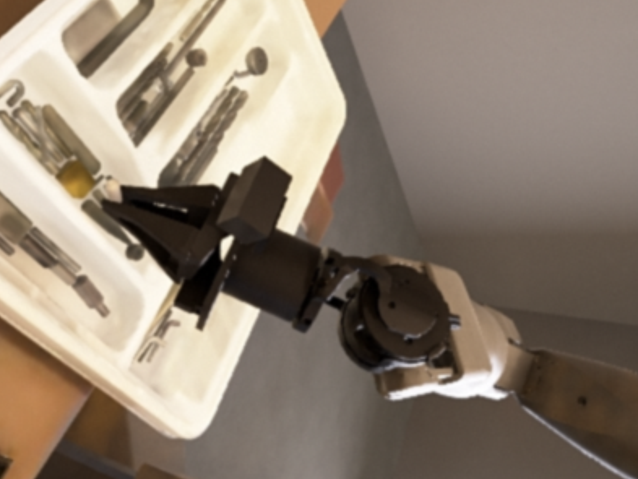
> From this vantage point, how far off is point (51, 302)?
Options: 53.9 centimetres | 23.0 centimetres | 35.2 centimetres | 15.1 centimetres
35.2 centimetres
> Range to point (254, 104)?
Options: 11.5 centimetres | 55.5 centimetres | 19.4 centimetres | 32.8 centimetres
55.5 centimetres
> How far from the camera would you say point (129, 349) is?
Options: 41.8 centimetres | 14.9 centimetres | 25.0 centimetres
41.8 centimetres
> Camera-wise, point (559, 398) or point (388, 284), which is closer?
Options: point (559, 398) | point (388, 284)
point (388, 284)
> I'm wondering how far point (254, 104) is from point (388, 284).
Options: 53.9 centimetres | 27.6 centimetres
27.6 centimetres
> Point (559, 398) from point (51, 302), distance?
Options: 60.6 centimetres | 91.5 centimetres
60.6 centimetres
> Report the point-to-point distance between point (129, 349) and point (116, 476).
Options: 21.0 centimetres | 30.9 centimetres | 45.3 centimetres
45.3 centimetres
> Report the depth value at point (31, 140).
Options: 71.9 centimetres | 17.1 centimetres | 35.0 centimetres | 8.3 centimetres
35.0 centimetres
